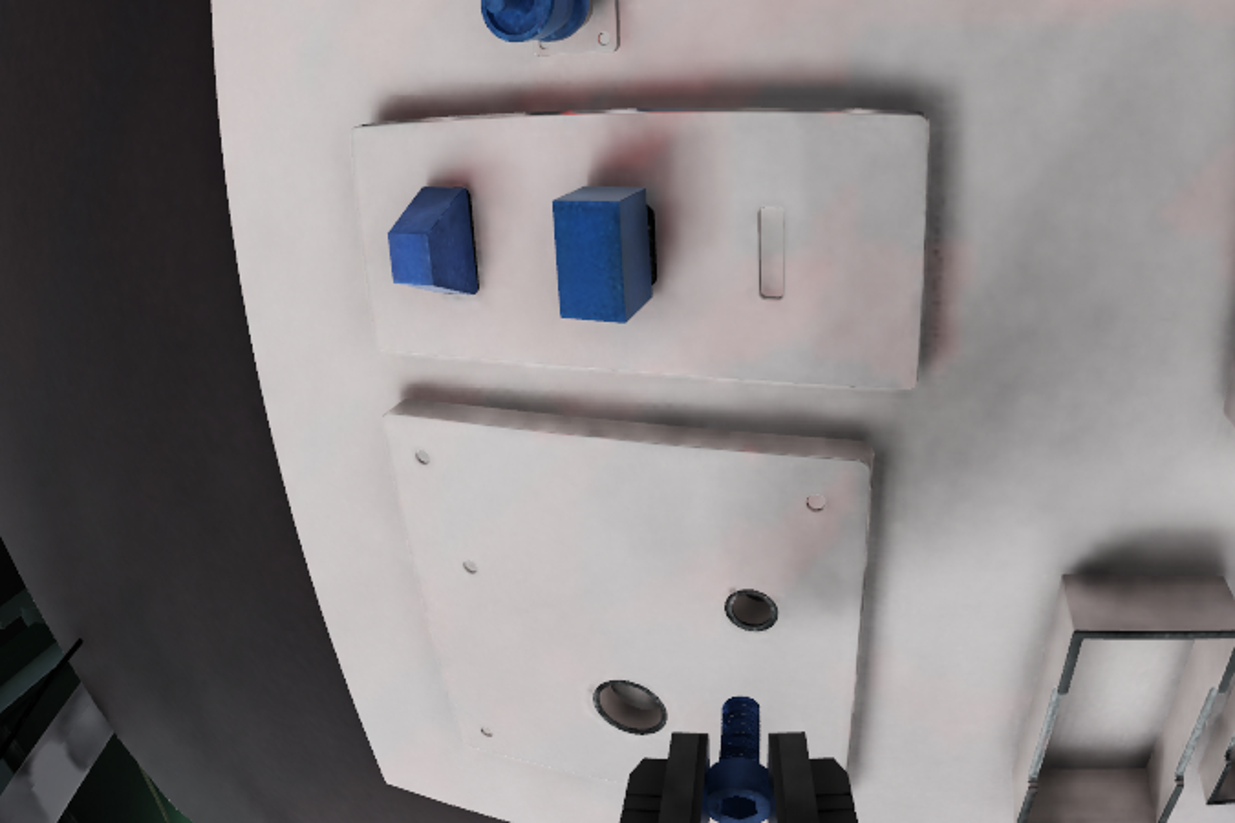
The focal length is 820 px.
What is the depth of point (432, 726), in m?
0.23
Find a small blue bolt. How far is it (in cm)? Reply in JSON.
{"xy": [743, 794], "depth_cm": 13.1}
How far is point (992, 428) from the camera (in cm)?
15.7
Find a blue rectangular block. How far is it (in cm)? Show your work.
Position in the image: (602, 258)
Opposite edges: (598, 186), (606, 321)
Size in the image = √((606 - 598)² + (321 - 186)²) = 135 px
Actual size ≈ 2.4 cm
Distance = focal length · actual size / size in the image = 820 · 2.4 / 135 = 14.6 cm
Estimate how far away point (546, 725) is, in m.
0.20
